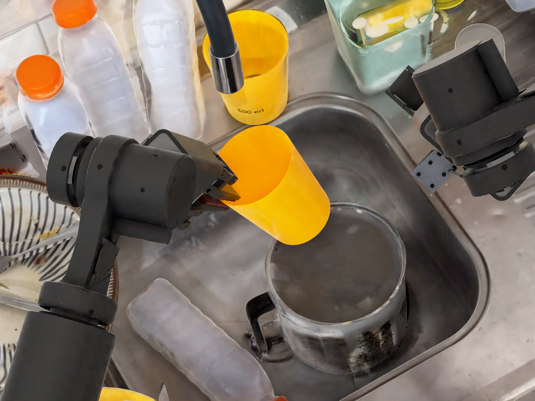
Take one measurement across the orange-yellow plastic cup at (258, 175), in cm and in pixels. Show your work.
True size ≈ 12.9 cm
Edges: (233, 137), (303, 242)
Size in the image = √((303 - 233)² + (242 - 137)²) = 126 px
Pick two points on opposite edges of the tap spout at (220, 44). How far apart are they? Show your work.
True size ≈ 2.5 cm
Edges: (208, 48), (236, 41)
Size in the image = √((236 - 208)² + (48 - 41)²) = 29 px
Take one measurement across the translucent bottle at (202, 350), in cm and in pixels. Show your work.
True size ≈ 6.8 cm
Edges: (182, 373), (222, 329)
Size in the image = √((222 - 182)² + (373 - 329)²) = 59 px
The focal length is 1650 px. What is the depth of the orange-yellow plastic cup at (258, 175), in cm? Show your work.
Depth = focal length · true size / size in the image = 1650 · 12.9 / 126 = 168.9 cm
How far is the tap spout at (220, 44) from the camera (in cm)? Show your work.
Depth = focal length · true size / size in the image = 1650 · 2.5 / 29 = 142.2 cm
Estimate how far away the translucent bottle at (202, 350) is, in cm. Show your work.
Depth = focal length · true size / size in the image = 1650 · 6.8 / 59 = 190.2 cm
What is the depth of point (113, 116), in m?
1.733
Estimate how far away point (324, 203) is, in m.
1.675
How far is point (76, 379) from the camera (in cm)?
122.4
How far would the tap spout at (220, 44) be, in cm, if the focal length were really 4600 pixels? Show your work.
Depth = focal length · true size / size in the image = 4600 · 2.5 / 29 = 396.6 cm
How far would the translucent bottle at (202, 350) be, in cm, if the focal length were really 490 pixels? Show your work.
Depth = focal length · true size / size in the image = 490 · 6.8 / 59 = 56.5 cm
